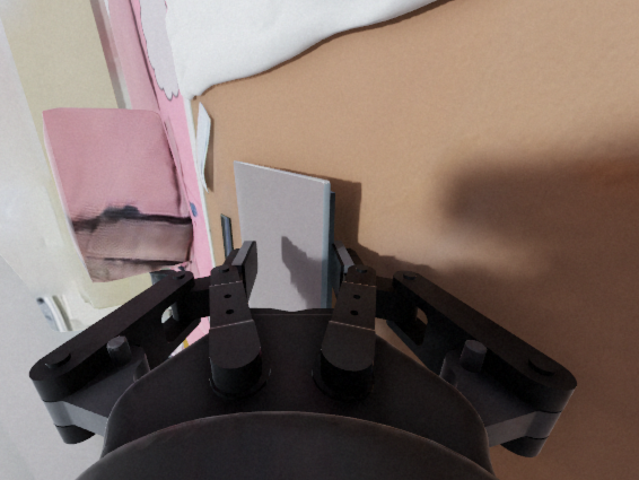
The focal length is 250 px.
For alignment with the pink bag @ 116,241, what lateral step should the arm take, in inches?
Answer:
Close to 12.9 inches left.
What's the distance to the pink bag @ 116,241 from the camera position, in inches?
Answer:
Roughly 18.6 inches from the viewpoint.
wrist camera: gripper needs up or down to point at the white paper strip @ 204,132?
Answer:
It has to go up to point at the white paper strip.
With respect to the gripper, is the white paper strip located on the left or on the right?
Answer:
Left, that's it.
